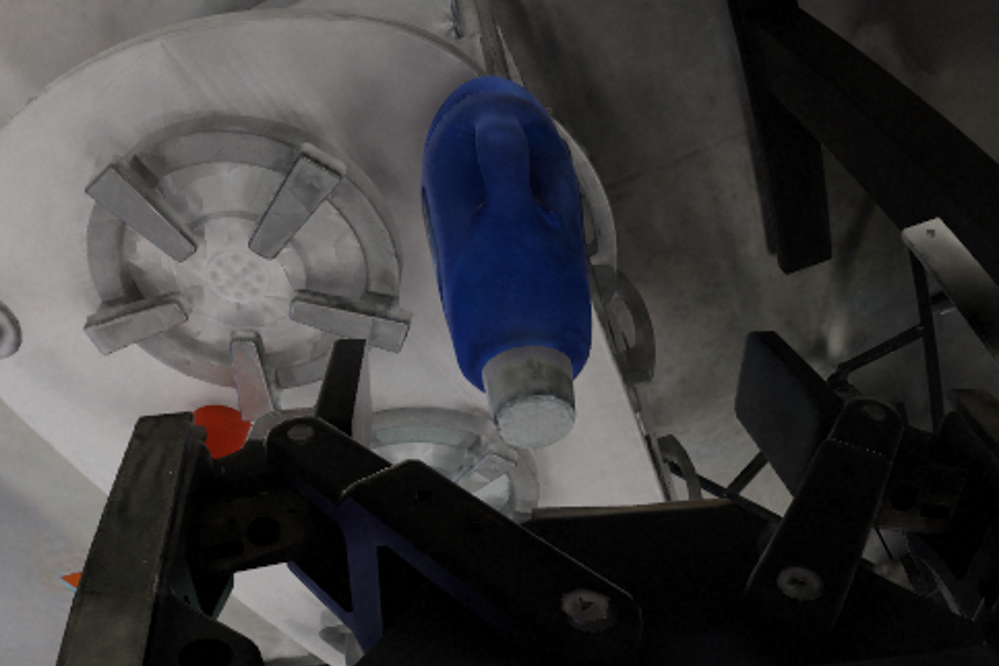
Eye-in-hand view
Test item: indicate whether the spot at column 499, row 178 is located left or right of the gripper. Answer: left
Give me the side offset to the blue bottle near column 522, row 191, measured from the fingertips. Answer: 0.005 m left
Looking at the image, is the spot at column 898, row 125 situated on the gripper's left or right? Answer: right
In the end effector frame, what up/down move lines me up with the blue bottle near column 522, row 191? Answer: 0.031 m up
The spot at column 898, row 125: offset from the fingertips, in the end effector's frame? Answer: 0.286 m right, 0.036 m up, 0.278 m forward
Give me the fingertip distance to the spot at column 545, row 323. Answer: 0.007 m
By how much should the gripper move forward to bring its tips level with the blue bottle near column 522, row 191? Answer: 0.031 m
